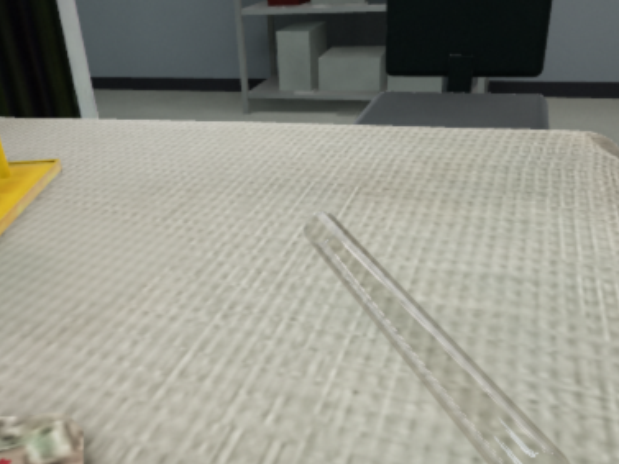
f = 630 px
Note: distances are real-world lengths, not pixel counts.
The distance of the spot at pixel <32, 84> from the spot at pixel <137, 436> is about 85cm.
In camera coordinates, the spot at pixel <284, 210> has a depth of 40cm.
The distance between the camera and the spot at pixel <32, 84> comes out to 93cm.
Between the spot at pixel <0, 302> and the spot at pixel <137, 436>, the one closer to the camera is the spot at pixel <137, 436>.
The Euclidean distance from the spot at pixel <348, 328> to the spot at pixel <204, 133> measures 33cm.
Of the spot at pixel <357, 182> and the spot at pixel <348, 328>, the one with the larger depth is the spot at pixel <357, 182>.
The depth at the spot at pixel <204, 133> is 57cm.
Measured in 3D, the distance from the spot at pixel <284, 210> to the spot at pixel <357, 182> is 7cm.
